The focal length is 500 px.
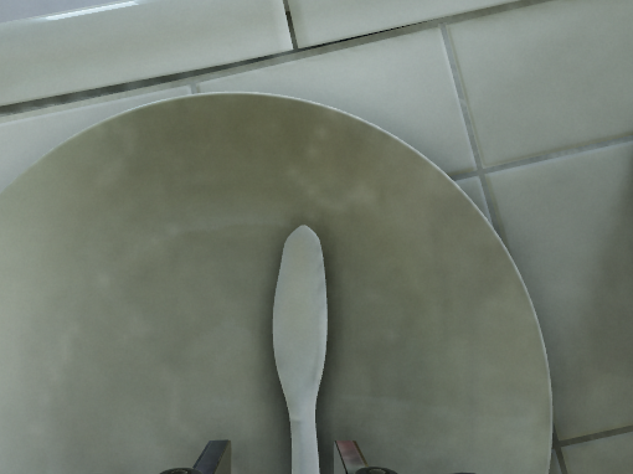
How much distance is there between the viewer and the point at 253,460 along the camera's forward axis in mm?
184

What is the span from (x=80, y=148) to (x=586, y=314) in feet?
0.666

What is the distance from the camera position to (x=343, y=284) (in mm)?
193

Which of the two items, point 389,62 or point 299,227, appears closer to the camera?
point 299,227

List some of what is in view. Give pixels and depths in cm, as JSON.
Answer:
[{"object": "white plastic knife", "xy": [300, 392], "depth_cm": 17.8}]

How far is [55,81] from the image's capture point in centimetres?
20.5

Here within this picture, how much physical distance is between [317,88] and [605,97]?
119 mm

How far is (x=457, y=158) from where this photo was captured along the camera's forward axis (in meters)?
0.207

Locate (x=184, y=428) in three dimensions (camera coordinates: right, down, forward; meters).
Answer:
(-0.050, 0.073, 0.185)

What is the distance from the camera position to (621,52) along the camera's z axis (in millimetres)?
213

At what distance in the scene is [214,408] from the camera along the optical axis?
18.7 cm

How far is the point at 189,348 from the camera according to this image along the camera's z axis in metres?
0.189

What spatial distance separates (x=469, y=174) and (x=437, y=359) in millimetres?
76

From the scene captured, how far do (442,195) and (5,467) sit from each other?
0.184m

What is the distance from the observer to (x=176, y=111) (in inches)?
7.00

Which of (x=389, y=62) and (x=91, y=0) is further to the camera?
(x=91, y=0)

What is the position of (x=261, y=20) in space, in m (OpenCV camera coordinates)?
(-0.023, -0.091, 0.208)

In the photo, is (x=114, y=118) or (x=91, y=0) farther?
(x=91, y=0)
